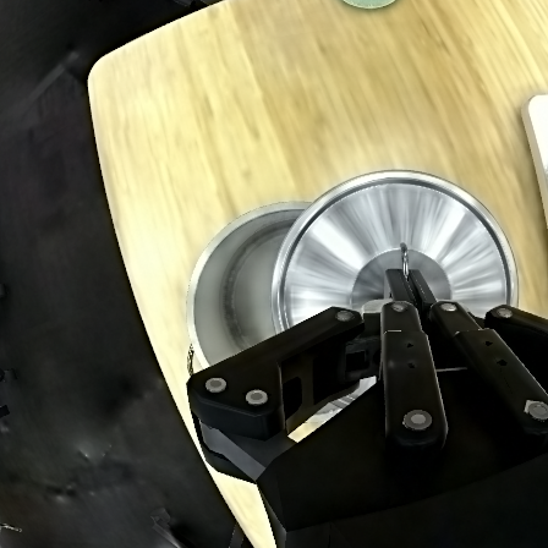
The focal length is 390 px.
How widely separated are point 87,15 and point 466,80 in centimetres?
150.9

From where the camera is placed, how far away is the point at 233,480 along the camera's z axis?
0.900 feet

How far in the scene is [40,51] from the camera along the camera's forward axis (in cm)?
117.4

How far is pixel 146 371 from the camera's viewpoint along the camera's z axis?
1.153m

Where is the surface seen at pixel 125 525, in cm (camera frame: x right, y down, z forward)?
(-60.4, 98.2, 122.5)

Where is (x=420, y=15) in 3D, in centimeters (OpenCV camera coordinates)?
(10.7, -19.5, 23.0)

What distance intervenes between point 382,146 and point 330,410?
0.172 m

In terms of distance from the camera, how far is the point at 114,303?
1156mm

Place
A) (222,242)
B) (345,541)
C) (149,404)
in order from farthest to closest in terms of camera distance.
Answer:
(149,404)
(222,242)
(345,541)

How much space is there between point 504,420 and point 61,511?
184.6 centimetres

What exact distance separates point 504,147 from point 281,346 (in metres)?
0.230

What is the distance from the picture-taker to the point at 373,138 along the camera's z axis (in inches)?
9.56

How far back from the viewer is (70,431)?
1.226 metres

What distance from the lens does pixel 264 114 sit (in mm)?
253

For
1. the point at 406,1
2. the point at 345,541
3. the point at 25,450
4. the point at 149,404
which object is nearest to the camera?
the point at 345,541

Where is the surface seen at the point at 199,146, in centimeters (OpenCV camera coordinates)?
(-5.5, -8.9, 26.2)

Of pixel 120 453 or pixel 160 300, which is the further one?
pixel 120 453

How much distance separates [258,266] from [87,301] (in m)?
1.100

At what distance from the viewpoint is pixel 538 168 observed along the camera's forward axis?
215mm

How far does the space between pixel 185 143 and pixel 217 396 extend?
0.222 m

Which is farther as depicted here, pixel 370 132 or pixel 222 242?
pixel 370 132

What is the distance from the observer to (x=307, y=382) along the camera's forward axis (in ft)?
0.348

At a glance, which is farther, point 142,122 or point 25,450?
point 25,450
